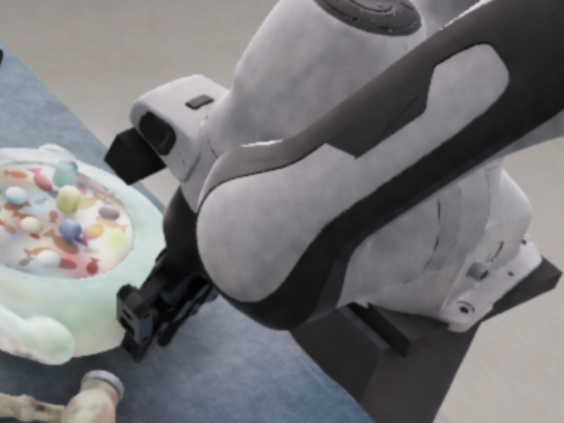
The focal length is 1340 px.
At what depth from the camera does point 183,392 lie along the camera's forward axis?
3.242ft

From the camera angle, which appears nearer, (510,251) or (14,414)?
(14,414)

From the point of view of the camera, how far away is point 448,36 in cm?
60.9

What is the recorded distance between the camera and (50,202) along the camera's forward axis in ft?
3.351

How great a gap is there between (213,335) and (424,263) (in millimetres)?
334

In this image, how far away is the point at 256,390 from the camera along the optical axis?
1010 millimetres

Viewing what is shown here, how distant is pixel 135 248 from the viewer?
1008mm

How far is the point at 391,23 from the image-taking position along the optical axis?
2.451 ft

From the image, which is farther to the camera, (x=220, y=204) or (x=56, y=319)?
(x=56, y=319)

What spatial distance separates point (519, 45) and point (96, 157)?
0.661 m

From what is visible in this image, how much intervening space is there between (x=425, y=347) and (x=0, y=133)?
0.416 m

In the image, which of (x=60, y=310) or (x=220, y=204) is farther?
(x=60, y=310)

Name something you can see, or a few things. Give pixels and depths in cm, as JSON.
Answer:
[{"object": "beige toy", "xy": [102, 387], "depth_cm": 93.0}]

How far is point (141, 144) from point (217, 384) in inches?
8.90

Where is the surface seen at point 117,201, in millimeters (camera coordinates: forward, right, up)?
(1050, -129, 8)

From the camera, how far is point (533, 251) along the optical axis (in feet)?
3.994

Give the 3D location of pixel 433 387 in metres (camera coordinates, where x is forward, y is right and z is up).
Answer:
(1.215, 0.136, -0.159)

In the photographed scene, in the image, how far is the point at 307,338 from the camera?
3.785ft
